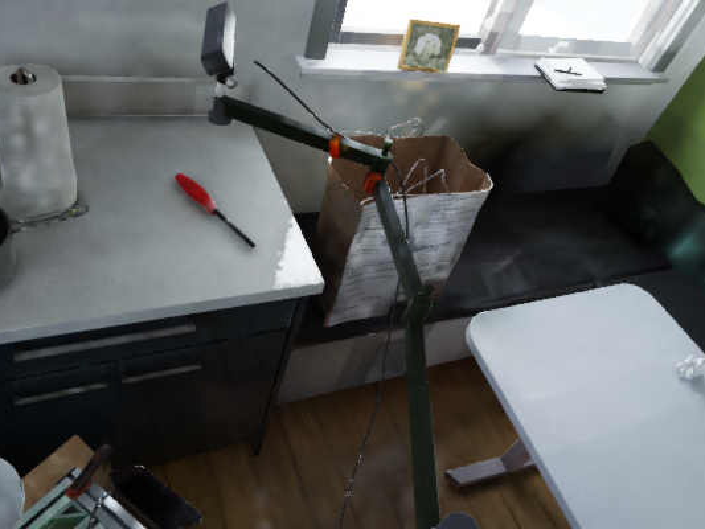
Check whether pixel x=12, y=138 lies at a greater depth than the crumpled wrapper at x=692, y=366.
A: Yes
B: No
B: No
Who's farther from the camera here, the cabinet door at x=158, y=430 or pixel x=352, y=523?
A: the cabinet door at x=158, y=430
B: pixel x=352, y=523
B: pixel x=352, y=523
quick check: pixel x=269, y=475 or pixel x=667, y=515 closer to cam?
A: pixel x=269, y=475
B: pixel x=667, y=515
B: pixel x=667, y=515
Distance between the crumpled wrapper at x=692, y=366 and the cabinet door at x=158, y=430 please
A: 2 ft
B: 5 ft
C: 3 ft
B: 5 ft
hey which is further back, pixel x=430, y=263 or pixel x=353, y=205
A: pixel x=430, y=263
B: pixel x=353, y=205
A: pixel x=430, y=263
What depth does the camera see pixel x=286, y=439 at?
A: 6 ft
B: 9 ft
C: 5 ft
D: 3 ft
A: 6 ft
